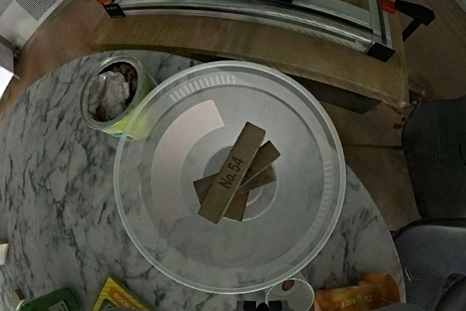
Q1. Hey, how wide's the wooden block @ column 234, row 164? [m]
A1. 0.017 metres

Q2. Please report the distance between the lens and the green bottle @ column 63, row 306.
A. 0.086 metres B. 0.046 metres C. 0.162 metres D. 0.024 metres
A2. C.

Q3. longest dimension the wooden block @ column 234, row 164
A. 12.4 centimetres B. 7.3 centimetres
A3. B.

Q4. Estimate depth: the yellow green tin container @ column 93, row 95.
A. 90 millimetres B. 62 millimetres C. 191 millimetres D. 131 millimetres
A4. C.

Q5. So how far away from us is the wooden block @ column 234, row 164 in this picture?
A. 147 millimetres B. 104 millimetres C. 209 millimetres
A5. A.

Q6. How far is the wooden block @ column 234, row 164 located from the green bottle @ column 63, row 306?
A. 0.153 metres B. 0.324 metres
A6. B.

